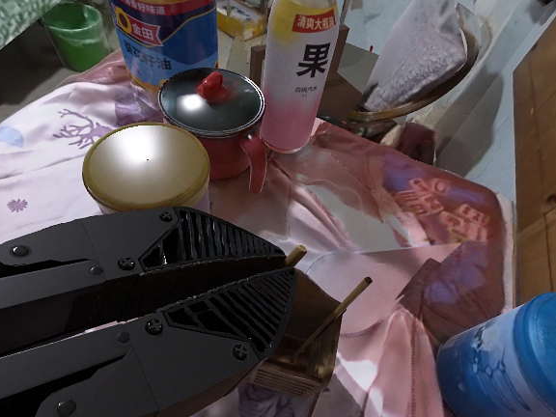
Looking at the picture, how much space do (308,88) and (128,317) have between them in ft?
1.55

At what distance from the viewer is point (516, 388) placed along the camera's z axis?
30.6cm

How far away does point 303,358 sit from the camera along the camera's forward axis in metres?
0.43

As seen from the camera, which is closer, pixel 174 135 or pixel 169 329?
pixel 169 329

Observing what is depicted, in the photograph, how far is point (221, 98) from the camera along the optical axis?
1.658 ft

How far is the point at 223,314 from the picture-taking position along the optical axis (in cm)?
10.5

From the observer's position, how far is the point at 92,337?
3.15 inches

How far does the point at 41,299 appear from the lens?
0.08 m

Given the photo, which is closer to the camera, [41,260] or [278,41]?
[41,260]

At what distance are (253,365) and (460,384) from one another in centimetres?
40.1

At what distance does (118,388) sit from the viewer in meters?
0.07

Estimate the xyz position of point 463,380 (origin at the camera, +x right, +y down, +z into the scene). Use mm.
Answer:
(221, 204, 377)

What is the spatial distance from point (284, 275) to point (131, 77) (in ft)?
2.08

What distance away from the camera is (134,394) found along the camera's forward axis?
0.08 m

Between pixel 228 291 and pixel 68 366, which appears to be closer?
pixel 68 366

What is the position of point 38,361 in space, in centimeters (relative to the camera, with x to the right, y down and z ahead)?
(-4.9, 3.2, 7.2)

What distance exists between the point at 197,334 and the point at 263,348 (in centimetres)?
2.2
